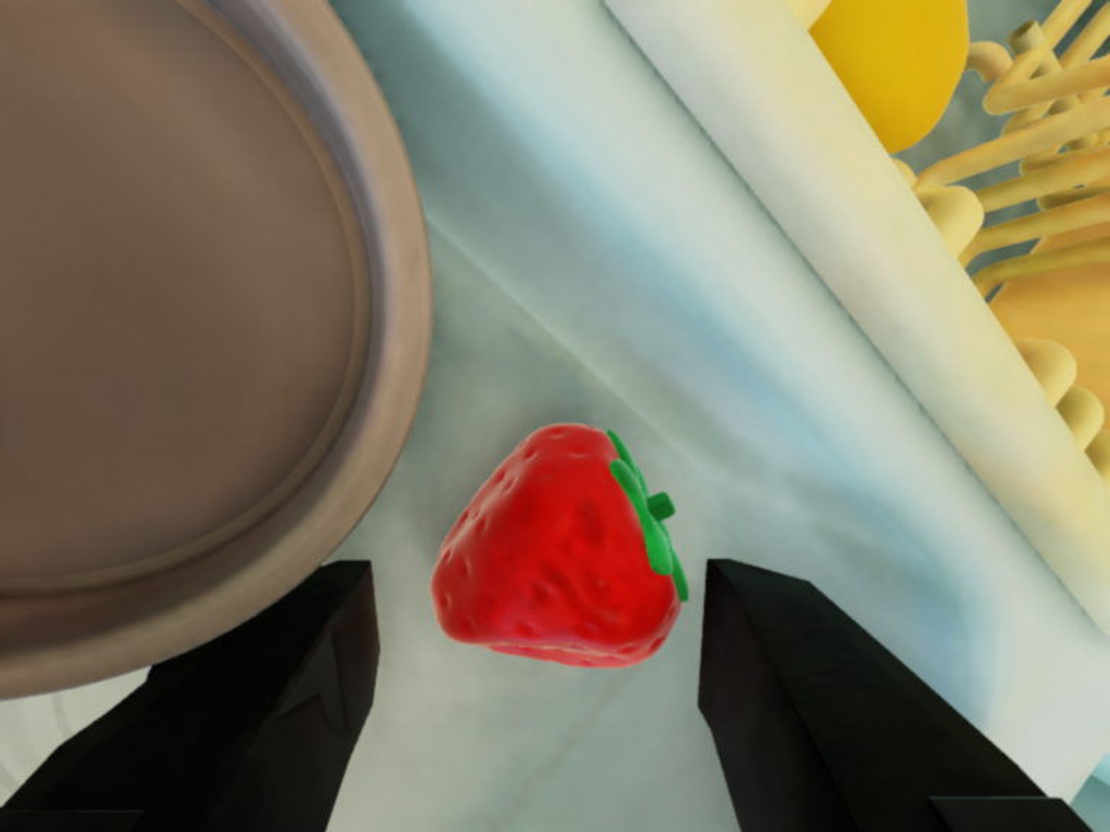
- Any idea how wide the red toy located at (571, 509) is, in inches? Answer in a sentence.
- Measured across, the red toy located at (571, 509) comes to 1.6 inches.
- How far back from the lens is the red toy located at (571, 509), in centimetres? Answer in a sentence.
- The range from the camera to the red toy located at (571, 509) is 6.8 centimetres.
